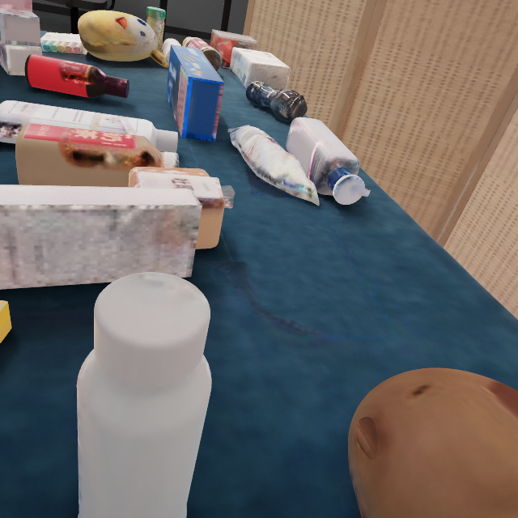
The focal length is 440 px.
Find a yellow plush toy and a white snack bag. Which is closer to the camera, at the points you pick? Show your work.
Yellow plush toy: at (126, 29), depth: about 90.2 cm
White snack bag: at (276, 161), depth: about 57.4 cm
Comparison: 57.4 < 90.2
Closer: white snack bag
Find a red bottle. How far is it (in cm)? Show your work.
Pixel: (60, 70)
Edge pixels: (62, 93), (68, 60)
Span in the image = sqrt((68 - 62)^2 + (93 - 60)^2) = 34 px
Actual span: about 5.0 cm
Depth = focal length * actual span / span in the image = 440 * 5.0 / 34 = 64.7 cm
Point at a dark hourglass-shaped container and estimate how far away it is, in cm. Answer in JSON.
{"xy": [260, 93], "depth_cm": 86.1}
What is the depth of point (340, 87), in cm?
150.9
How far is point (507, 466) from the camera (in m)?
0.177
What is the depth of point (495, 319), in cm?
43.4
